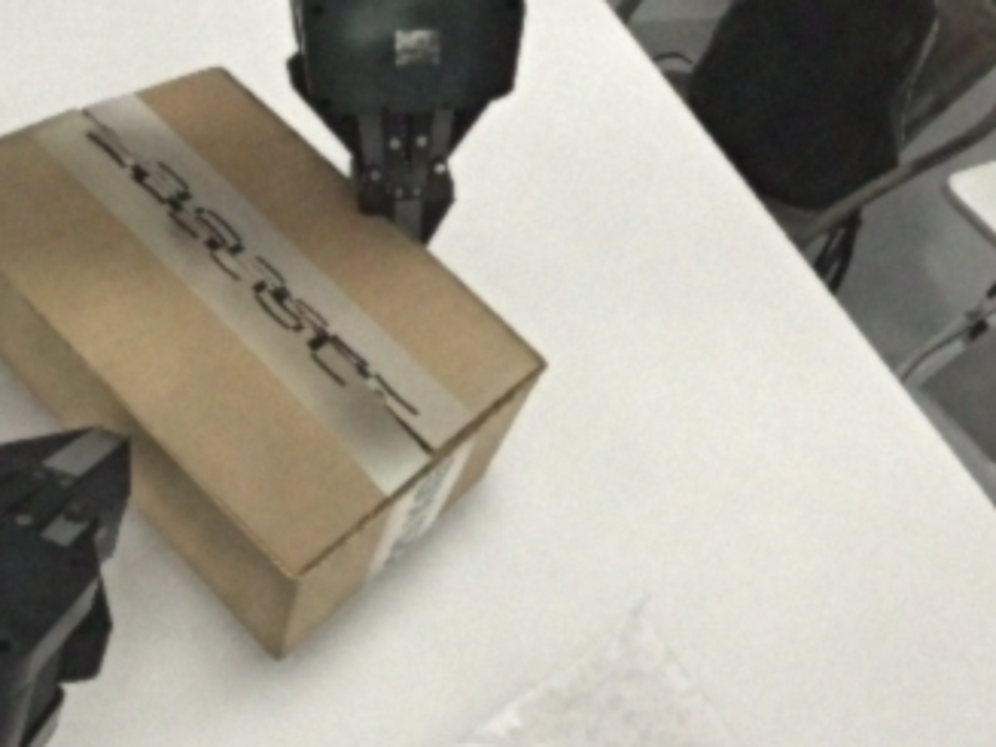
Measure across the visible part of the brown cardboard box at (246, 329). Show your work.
Actual size ~ 23.2 cm
Edges: (52, 116), (426, 527)
Apparent size = sqrt((426 - 52)**2 + (527 - 116)**2) = 556 px
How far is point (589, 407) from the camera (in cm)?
45.8
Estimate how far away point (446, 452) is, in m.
0.29
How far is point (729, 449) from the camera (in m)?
0.47
